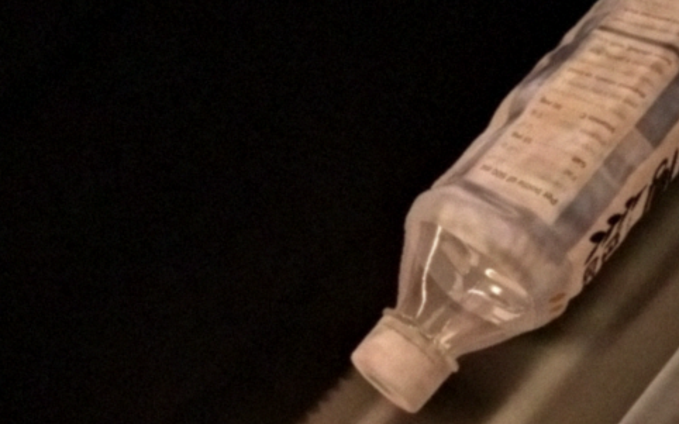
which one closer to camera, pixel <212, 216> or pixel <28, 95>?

pixel <212, 216>

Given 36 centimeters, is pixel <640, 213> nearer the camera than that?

yes

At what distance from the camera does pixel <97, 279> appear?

34.4 centimeters

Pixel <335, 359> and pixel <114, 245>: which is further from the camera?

pixel <114, 245>

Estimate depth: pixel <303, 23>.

43.9 centimeters

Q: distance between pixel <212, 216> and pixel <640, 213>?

21.0 centimeters

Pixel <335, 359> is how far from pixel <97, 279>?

15.9 centimeters

